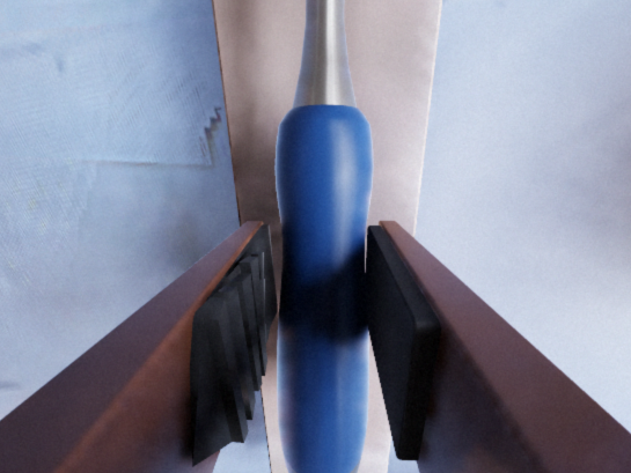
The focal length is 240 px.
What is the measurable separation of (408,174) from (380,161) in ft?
0.03

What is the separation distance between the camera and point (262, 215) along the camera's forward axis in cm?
8.5

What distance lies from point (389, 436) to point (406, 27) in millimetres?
166

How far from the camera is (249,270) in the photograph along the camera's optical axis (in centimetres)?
4.3

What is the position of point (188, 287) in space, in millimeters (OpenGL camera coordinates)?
(-18, -7, -35)

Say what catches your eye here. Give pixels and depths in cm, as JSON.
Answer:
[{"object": "blue handled chisel", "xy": [334, 180], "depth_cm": 4.4}]

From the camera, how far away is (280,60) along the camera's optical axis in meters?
0.07

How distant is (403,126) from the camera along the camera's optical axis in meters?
0.07

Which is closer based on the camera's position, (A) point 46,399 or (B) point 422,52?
(A) point 46,399

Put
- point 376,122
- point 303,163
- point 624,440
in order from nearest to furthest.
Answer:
point 624,440 < point 303,163 < point 376,122

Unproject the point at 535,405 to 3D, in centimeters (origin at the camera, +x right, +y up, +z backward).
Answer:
(1.7, -1.3, -2.0)

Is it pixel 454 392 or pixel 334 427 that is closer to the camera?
pixel 454 392

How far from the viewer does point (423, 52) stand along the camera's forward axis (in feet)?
0.21

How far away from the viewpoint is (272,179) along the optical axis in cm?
8.0

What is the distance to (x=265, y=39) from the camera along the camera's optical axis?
65 millimetres

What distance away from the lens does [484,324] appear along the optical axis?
28 mm

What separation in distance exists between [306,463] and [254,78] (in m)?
0.11
